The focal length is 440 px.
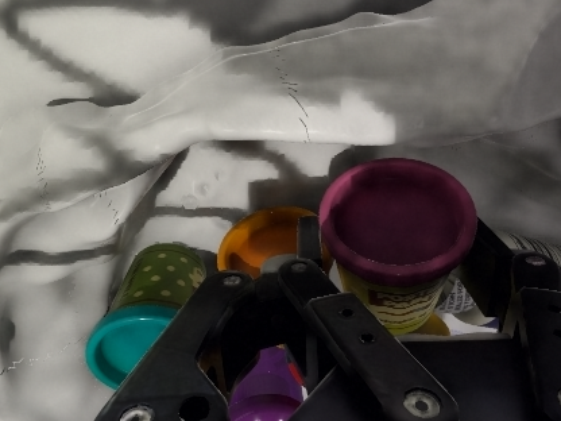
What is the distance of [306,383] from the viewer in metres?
0.112

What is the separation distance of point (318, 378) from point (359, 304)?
0.021 metres

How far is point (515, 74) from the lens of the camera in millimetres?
111

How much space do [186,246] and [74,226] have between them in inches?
2.80

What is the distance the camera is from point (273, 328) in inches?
4.73

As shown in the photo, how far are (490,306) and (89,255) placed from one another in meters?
0.140

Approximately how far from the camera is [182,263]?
7.97 inches

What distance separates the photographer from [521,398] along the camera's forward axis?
0.078m

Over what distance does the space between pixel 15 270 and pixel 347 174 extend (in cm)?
12.5

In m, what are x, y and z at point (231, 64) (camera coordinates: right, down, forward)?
(-0.016, -0.048, 0.148)

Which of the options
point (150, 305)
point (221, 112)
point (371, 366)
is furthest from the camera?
point (150, 305)

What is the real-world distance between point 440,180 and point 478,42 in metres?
0.045

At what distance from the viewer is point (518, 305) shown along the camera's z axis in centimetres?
10.1

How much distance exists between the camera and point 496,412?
2.98 inches

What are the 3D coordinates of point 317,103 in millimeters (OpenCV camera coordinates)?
(10, -30, 124)

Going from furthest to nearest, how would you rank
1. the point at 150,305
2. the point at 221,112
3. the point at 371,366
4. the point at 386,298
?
the point at 150,305, the point at 386,298, the point at 221,112, the point at 371,366

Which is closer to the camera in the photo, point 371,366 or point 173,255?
point 371,366

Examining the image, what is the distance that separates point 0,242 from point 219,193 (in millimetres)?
88

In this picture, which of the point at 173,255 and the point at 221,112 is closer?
the point at 221,112

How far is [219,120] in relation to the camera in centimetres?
12.6

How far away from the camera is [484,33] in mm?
127

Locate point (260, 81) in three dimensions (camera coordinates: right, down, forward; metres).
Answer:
(-0.006, -0.040, 0.138)

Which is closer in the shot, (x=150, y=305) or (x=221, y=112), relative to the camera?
(x=221, y=112)
